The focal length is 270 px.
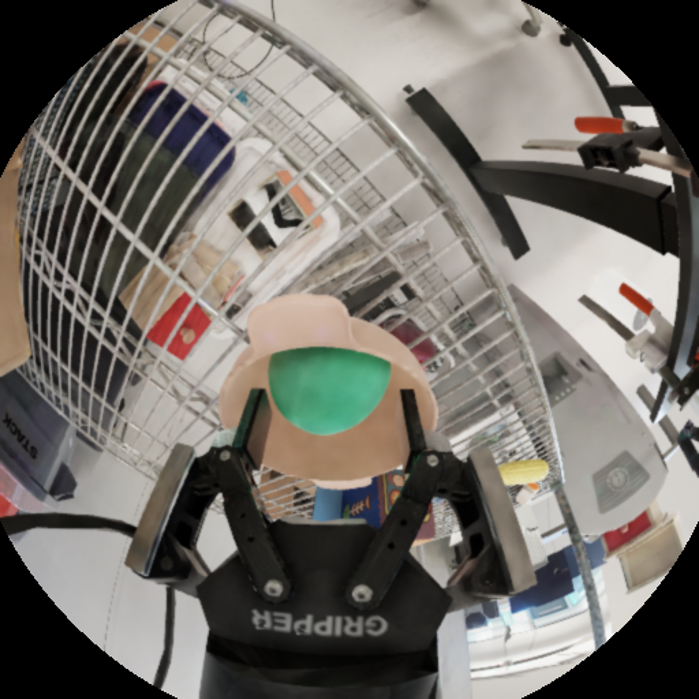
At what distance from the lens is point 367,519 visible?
0.728ft

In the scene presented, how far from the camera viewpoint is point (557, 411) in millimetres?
511

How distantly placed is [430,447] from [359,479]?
0.087 m

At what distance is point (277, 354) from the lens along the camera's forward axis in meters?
0.121

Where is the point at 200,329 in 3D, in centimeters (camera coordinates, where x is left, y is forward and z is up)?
(25.7, 41.2, 3.4)

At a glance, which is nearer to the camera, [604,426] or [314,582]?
[314,582]

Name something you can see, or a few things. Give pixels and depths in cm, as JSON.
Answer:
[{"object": "yellow toy corn", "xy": [534, 466], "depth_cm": 26.4}]

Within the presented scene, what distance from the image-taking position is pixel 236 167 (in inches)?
16.68

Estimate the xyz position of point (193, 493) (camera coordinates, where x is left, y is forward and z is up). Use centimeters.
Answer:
(7.1, 9.6, -6.6)

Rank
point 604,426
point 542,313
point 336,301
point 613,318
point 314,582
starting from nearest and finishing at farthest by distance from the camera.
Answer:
point 314,582
point 336,301
point 613,318
point 604,426
point 542,313

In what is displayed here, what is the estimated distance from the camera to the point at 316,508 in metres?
0.225

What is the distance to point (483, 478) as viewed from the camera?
0.272 ft

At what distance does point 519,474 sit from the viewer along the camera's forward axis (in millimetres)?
260

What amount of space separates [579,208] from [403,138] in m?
0.423

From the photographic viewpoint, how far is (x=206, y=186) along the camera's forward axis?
0.377 meters

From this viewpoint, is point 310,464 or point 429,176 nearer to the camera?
point 429,176

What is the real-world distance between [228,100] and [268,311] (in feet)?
0.374

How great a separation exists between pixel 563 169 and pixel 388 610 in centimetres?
55.3
